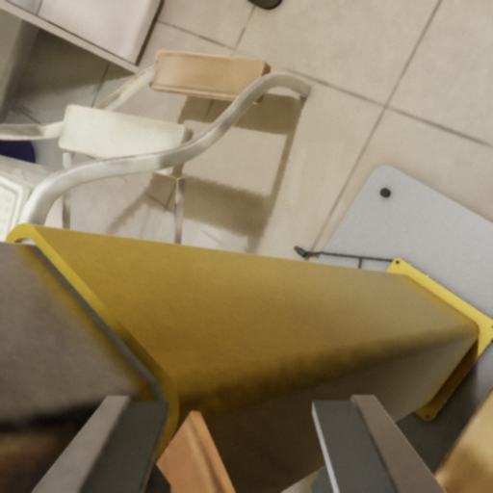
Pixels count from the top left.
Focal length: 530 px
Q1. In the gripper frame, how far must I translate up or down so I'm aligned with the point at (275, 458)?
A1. Offset is 14.4 cm down.

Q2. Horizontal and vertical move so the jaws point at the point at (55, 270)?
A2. 10.2 cm left and 0.2 cm up, roughly.

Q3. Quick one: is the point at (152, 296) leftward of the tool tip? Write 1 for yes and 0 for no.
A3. 1

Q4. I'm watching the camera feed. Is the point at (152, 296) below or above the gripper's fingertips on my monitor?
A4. The point at (152, 296) appears above the gripper's fingertips in the frame.

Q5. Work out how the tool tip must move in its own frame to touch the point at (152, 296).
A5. It's 5.1 cm left, 1.4 cm down and 19.4 cm forward.

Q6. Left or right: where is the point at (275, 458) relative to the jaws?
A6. The answer is right.

